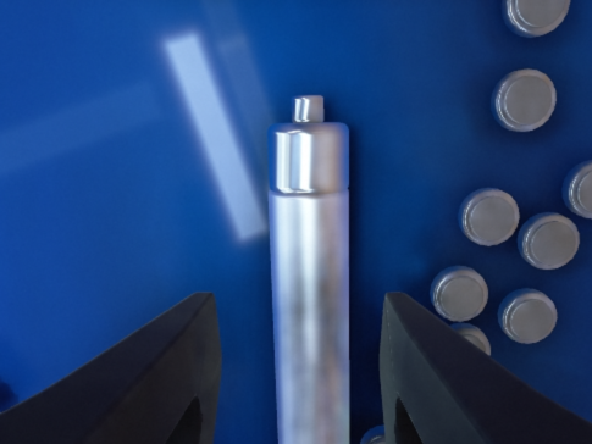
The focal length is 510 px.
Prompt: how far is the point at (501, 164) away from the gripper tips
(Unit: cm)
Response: 4.3

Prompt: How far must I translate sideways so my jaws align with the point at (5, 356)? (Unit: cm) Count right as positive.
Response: -5.5

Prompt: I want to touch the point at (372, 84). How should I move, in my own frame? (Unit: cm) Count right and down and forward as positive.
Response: (1.2, -3.0, 2.4)

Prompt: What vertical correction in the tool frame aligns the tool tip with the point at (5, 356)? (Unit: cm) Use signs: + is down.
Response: 1.6

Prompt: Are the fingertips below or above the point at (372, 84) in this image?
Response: below

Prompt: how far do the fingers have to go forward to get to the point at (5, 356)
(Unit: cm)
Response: 1.1

